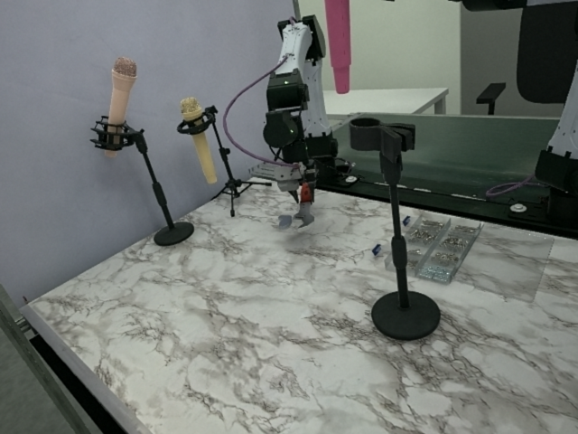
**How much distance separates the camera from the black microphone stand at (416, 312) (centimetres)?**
Approximately 66.2 cm.

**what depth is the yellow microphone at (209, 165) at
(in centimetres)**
Approximately 109.8 cm.

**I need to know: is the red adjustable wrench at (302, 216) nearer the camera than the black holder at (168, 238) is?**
Yes.

